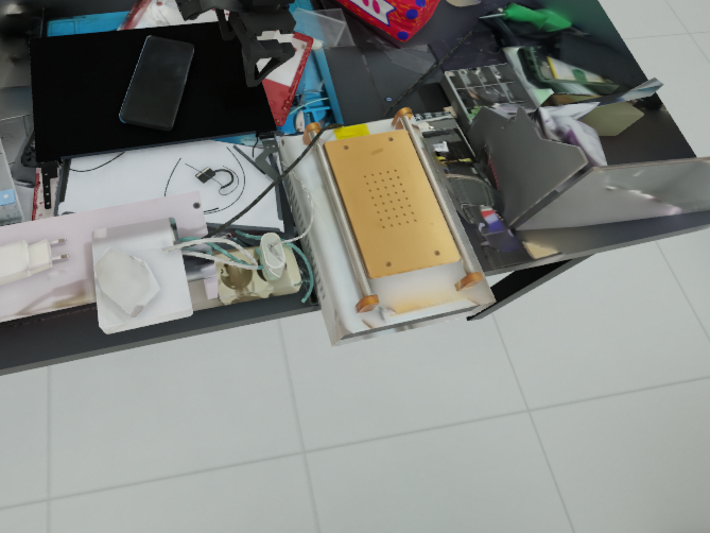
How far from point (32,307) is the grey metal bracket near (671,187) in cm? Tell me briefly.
Around 79.2 cm, point to point.

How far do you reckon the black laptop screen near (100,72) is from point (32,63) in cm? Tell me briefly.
About 10.1 cm apart.

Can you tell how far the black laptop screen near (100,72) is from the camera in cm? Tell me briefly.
Close to 68.3 cm.

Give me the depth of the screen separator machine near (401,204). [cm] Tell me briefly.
Somewhere near 63.7 cm.

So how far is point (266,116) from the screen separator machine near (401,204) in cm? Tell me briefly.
approx 25.1 cm

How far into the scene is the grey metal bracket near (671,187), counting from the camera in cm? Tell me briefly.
Around 75.0 cm.

